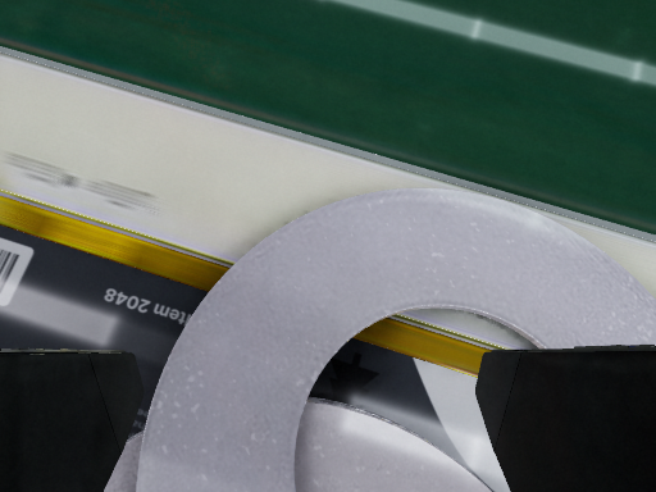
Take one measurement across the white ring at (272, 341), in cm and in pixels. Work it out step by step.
Physical span ≈ 17.0 cm
Edge pixels: (148, 414), (584, 237)
Span in pixels = sqrt((584 - 148)^2 + (414 - 237)^2) = 471 px
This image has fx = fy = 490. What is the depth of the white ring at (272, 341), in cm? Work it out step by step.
Distance from the camera = focal length * physical span / span in pixels = 490 * 17.0 / 471 = 17.7 cm
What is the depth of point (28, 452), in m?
0.065
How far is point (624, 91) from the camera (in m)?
0.219
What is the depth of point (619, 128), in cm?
21.4
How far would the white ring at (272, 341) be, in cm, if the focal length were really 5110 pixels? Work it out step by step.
Distance from the camera = focal length * physical span / span in pixels = 5110 * 17.0 / 471 = 184.4 cm
